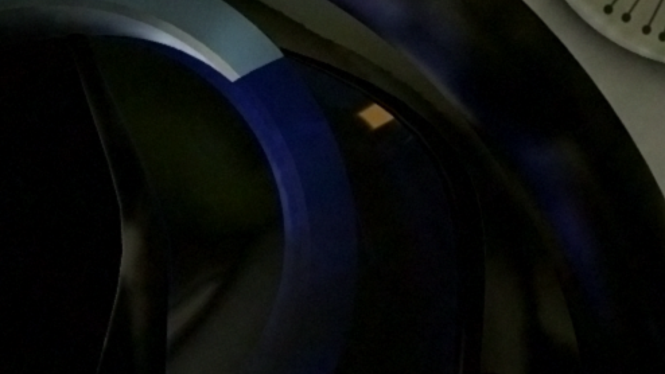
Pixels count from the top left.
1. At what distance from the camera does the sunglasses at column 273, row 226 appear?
Approx. 0.100 metres.
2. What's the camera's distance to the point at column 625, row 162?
Approx. 0.088 metres.
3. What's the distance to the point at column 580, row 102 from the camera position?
Approx. 0.086 metres.
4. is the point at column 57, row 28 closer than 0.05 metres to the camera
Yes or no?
No.
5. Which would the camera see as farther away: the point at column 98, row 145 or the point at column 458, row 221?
The point at column 98, row 145.
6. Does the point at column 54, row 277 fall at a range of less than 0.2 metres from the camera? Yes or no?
Yes.
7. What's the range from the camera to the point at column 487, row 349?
Approx. 0.139 metres.
